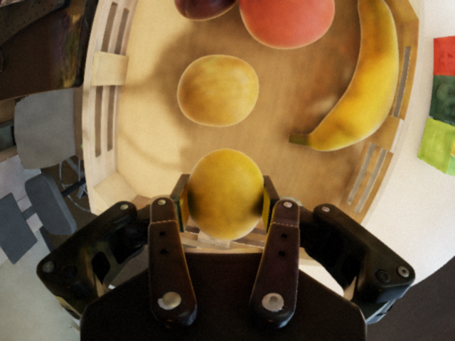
Find the real distance, not the image one, between the yellow banana at (x=334, y=131) and the swivel chair at (x=20, y=241). Use mm. Number only.
1670
How wide is the yellow fruit at (x=240, y=190) from the gripper's point of view? Use mm. Number only.
45
Where along the depth axis is the swivel chair at (x=20, y=241), counting from the camera? Use mm. Number only.
756
